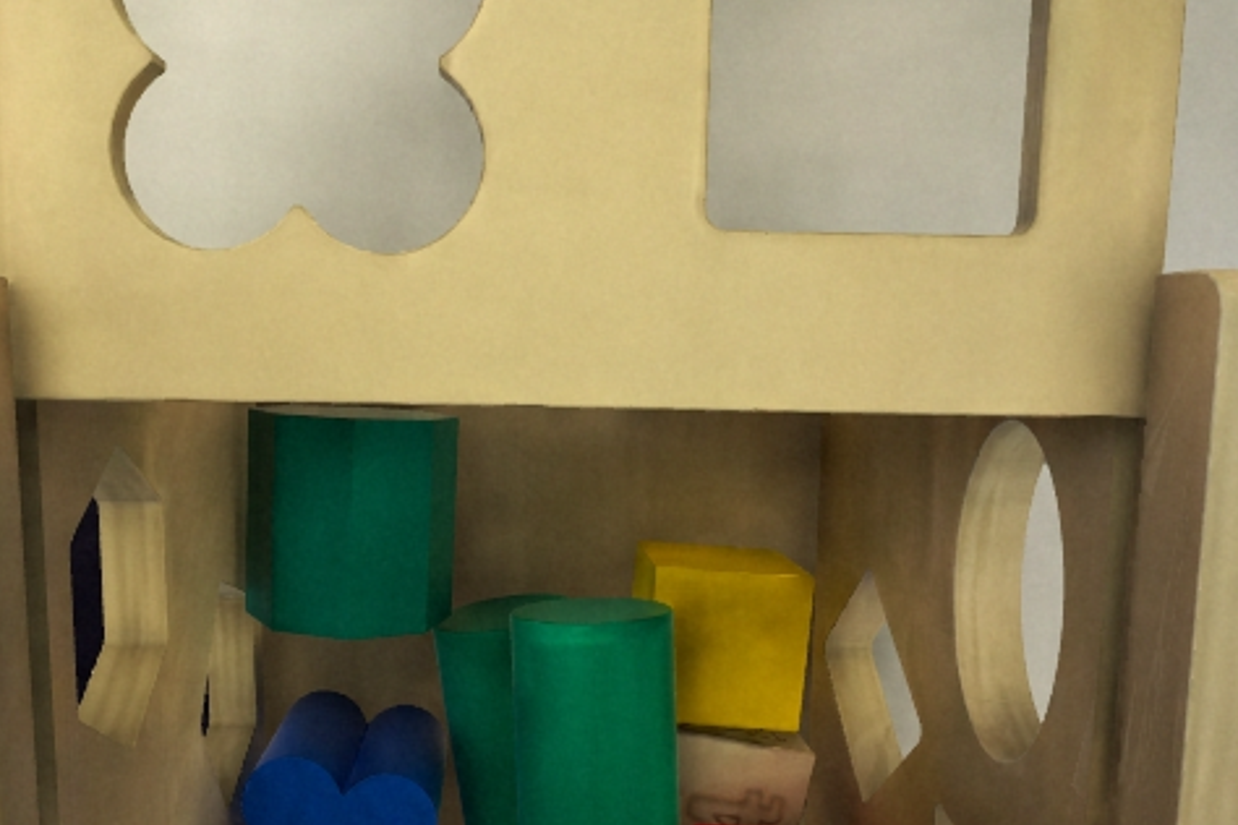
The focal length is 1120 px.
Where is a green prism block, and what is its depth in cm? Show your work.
Location: (361, 570)
Opposite edges: (345, 639), (354, 407)
Apparent size = sqrt((354 - 345)^2 + (639 - 407)^2) = 232 px
Actual size ≈ 4.4 cm
Distance = focal length * actual size / apparent size = 1120 * 4.4 / 232 = 21.2 cm
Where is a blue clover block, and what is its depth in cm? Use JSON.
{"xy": [322, 821], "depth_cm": 20.6}
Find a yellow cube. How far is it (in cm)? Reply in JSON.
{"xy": [740, 672], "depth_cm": 21.3}
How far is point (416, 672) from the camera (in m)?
0.24
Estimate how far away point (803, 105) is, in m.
0.24
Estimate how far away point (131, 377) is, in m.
0.12
